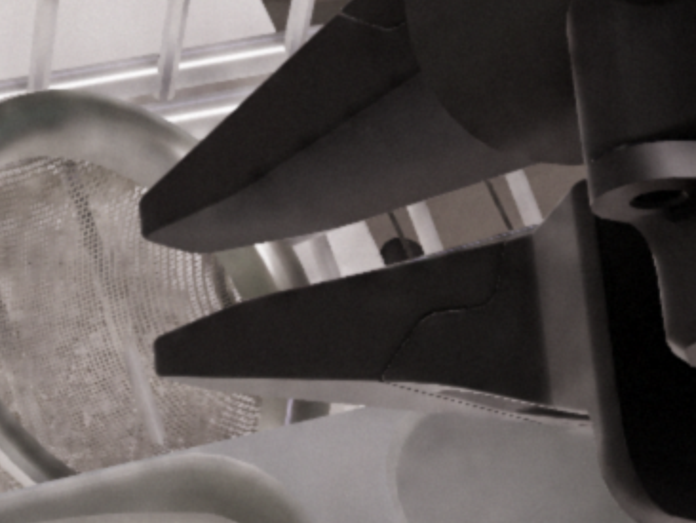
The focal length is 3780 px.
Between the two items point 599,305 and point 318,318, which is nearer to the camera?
point 599,305

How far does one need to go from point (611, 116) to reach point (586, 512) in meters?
0.319

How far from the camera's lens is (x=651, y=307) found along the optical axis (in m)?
0.325

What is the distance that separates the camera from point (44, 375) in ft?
2.045

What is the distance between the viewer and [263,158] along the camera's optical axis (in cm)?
37.1

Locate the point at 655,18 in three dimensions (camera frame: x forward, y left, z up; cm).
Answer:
(26.0, -2.1, 1.7)

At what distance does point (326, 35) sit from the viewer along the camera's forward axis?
1.204 feet

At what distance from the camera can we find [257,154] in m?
0.372

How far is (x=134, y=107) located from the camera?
0.615 m

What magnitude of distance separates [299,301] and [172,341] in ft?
0.063

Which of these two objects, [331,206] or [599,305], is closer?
[599,305]

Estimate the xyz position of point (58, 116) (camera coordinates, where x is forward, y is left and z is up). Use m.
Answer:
(0.605, 0.046, 0.023)

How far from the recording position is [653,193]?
0.264m

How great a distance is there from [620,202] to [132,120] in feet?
1.171

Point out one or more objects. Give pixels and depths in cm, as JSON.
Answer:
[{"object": "silver wire dish rack", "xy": [229, 58], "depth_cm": 65.7}]

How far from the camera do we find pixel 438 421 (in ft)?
1.688

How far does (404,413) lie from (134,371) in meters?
0.129
